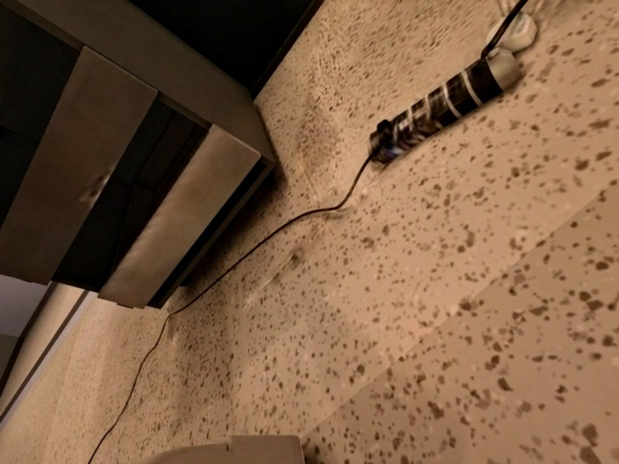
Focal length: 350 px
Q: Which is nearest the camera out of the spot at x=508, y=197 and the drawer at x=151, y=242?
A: spot at x=508, y=197
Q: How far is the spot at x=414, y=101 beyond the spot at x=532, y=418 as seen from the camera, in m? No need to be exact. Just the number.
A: 0.32
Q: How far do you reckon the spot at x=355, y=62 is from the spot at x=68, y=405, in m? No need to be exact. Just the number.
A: 2.03
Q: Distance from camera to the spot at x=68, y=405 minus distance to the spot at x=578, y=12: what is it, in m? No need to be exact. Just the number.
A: 1.25
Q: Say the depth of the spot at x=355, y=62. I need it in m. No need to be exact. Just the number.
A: 0.91
